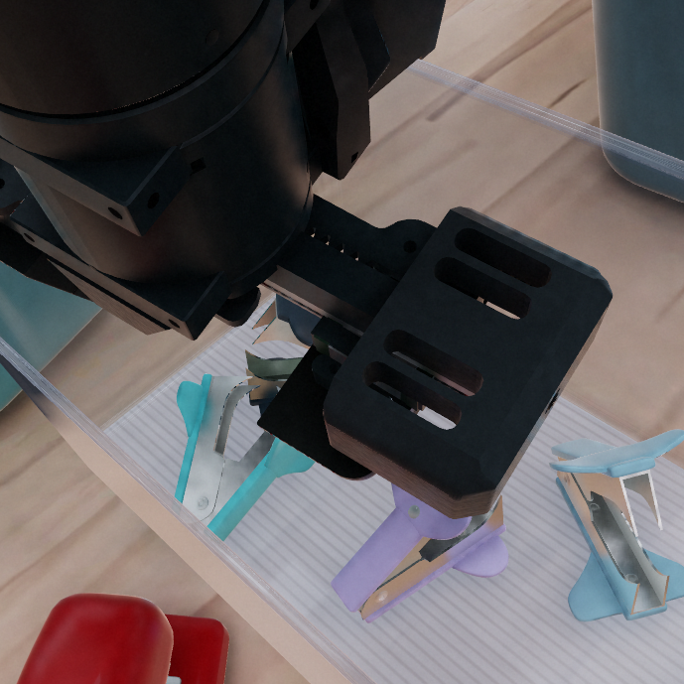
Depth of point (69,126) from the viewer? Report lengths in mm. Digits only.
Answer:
137
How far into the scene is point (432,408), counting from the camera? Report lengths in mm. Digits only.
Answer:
182
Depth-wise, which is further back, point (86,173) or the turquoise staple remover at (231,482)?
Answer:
turquoise staple remover at (231,482)
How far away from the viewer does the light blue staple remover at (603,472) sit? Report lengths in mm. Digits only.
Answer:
248
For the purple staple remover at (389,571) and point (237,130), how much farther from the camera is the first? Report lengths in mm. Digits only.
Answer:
108
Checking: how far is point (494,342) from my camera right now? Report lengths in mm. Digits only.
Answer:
177
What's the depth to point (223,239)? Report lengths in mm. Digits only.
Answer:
174
